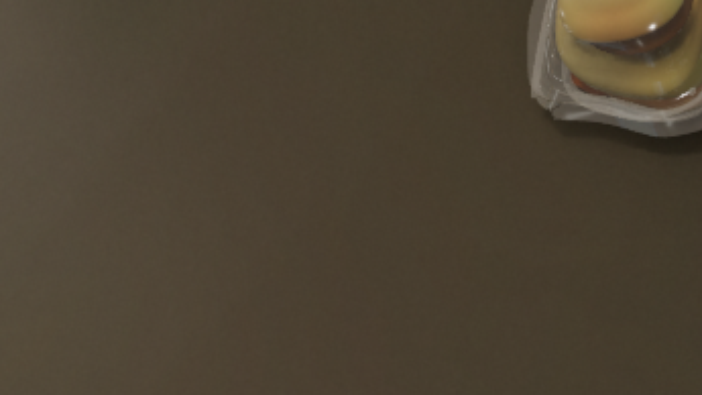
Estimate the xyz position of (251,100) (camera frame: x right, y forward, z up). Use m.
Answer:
(-0.020, 0.410, 0.019)

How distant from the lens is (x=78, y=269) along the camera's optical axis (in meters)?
0.402

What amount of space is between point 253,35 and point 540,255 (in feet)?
0.276

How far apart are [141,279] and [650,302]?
0.326 feet

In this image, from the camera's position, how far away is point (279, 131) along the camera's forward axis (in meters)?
0.404

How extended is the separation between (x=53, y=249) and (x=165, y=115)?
35 mm

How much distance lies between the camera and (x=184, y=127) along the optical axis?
41.2 centimetres

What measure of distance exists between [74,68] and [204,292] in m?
0.067

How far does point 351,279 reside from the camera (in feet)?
1.248

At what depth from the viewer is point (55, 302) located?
1.311 feet

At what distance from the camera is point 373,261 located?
0.381m

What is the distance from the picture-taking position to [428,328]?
14.55 inches

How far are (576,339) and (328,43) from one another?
8.8 centimetres

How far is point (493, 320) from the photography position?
14.41 inches

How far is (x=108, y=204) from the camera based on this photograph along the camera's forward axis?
408mm

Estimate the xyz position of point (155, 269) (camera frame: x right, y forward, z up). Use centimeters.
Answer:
(-3.7, 39.6, -1.4)

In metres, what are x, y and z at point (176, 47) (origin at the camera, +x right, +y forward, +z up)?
(-0.035, 0.424, 0.030)
